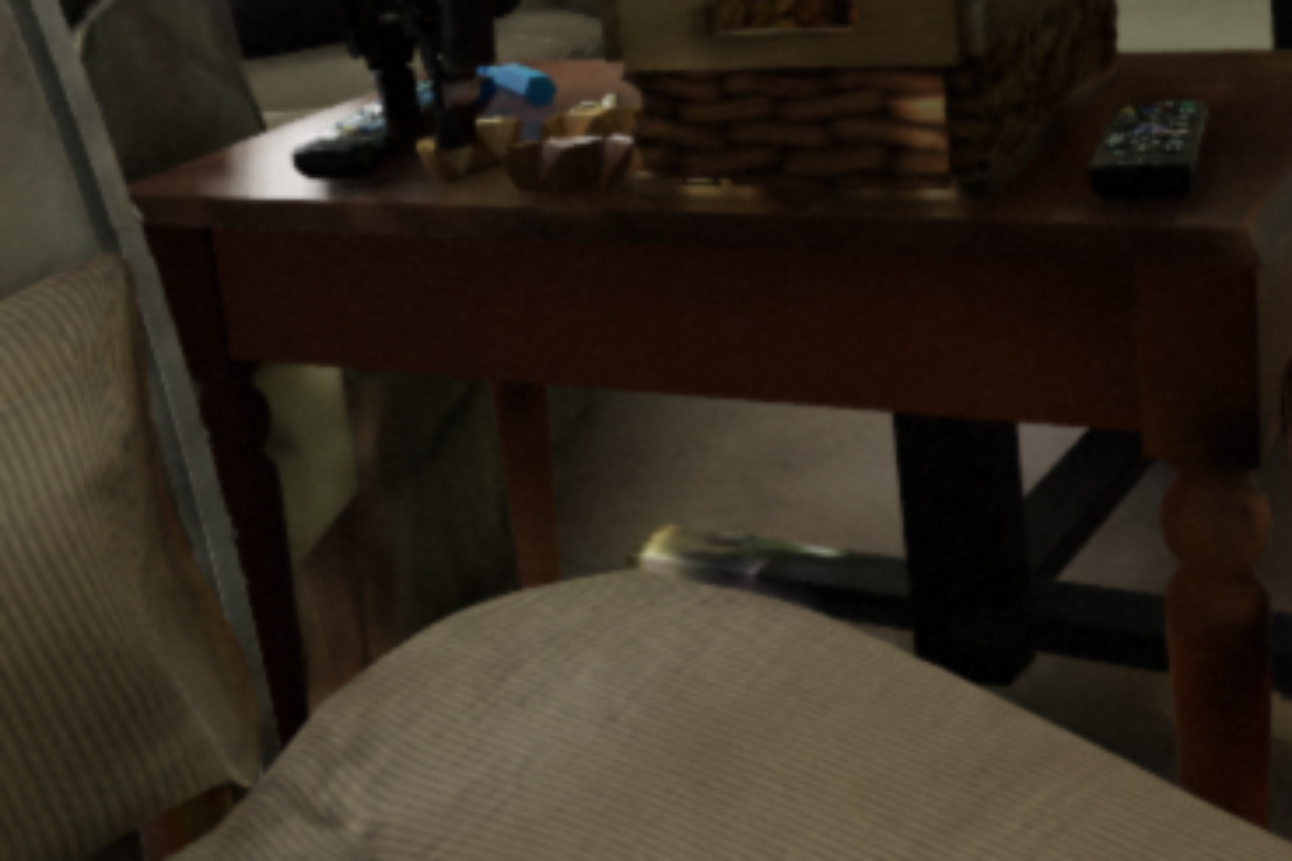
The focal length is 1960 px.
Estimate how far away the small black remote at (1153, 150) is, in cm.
85.9
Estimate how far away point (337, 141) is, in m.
1.11
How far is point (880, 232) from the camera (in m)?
0.93
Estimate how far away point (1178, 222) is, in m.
0.86
